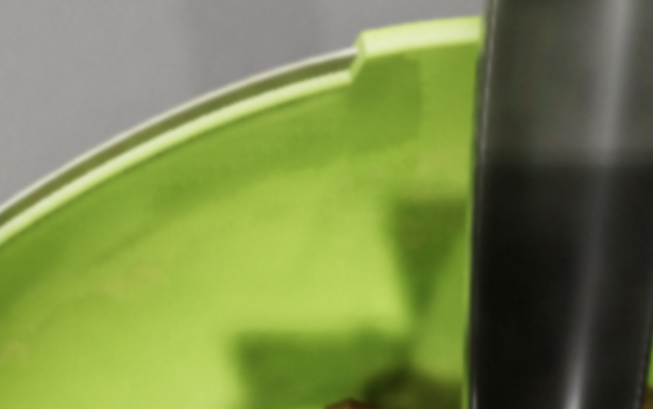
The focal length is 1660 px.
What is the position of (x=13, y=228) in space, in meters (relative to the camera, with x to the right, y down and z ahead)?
(-0.033, 0.003, 0.175)

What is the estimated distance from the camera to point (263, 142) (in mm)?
193

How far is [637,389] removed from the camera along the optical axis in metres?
0.179

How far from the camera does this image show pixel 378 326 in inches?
9.35

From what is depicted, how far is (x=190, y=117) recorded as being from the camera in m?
0.177

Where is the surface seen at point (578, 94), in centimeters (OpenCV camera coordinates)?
(2.6, -1.1, 17.3)

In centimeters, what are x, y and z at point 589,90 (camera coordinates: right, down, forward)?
(2.7, -1.2, 17.3)

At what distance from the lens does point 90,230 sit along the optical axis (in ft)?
0.637

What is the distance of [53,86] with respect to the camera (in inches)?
10.39

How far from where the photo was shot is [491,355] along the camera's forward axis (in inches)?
7.01

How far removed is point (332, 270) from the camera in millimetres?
229

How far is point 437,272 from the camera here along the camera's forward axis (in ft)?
0.762
